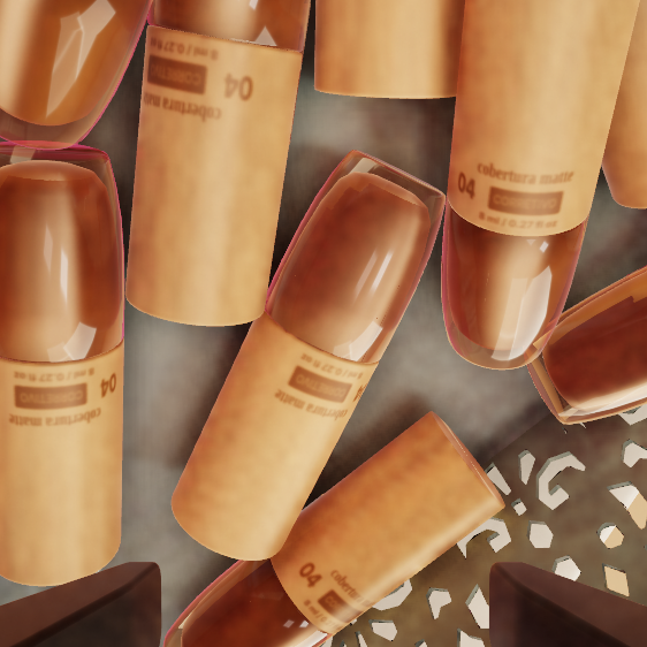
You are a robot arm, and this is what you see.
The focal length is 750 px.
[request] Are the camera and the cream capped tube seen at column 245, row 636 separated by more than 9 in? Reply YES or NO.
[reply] NO
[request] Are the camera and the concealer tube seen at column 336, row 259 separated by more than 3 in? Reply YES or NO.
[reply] YES
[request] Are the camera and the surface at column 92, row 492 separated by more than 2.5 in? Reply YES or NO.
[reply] YES
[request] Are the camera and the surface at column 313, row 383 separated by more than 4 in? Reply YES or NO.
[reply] YES
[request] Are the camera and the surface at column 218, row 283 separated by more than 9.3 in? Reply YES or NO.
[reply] NO
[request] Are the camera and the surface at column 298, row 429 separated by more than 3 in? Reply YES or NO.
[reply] YES
